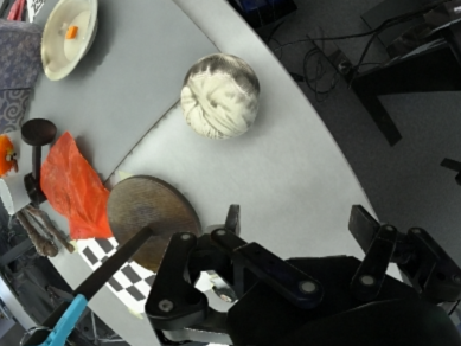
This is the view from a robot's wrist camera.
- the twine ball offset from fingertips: left by 6.1 centimetres; up by 8.7 centimetres; forward by 3.6 centimetres
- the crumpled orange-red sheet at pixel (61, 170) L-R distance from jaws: left by 35.5 centimetres
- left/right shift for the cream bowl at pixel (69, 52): left by 34.1 centimetres
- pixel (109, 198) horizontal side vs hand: left
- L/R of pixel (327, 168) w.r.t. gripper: right
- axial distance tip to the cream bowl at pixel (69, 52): 12.9 centimetres
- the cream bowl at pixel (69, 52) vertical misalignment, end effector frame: up by 19.8 centimetres
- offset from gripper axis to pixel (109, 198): left by 25.7 centimetres; down by 4.8 centimetres
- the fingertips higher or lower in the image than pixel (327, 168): lower
